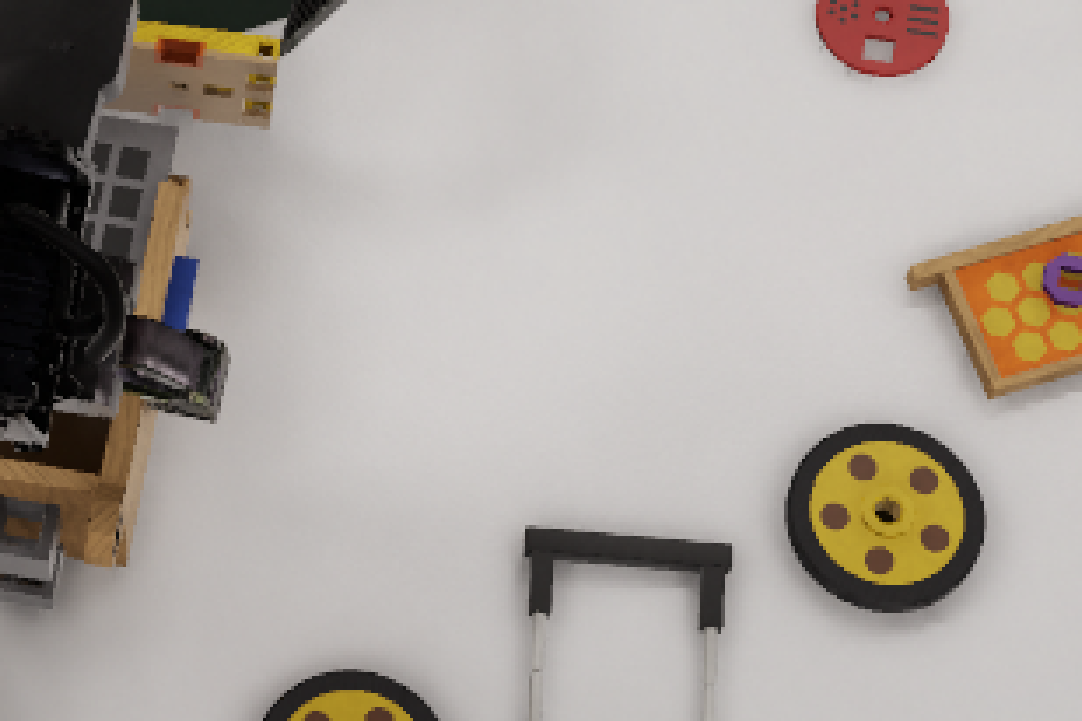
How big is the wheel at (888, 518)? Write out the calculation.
Real span: about 8.2 cm
Opposite edges: (785, 518), (987, 518)
Span in pixels = 987 - 785 = 202 px
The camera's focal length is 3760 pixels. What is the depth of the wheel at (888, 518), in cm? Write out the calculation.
Distance = focal length * real span / span in pixels = 3760 * 8.2 / 202 = 152.6 cm
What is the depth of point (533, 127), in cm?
162.7
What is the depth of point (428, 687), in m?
1.517
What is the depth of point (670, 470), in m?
1.555
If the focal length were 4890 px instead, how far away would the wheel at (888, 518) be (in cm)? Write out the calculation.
Distance = focal length * real span / span in pixels = 4890 * 8.2 / 202 = 198.5 cm
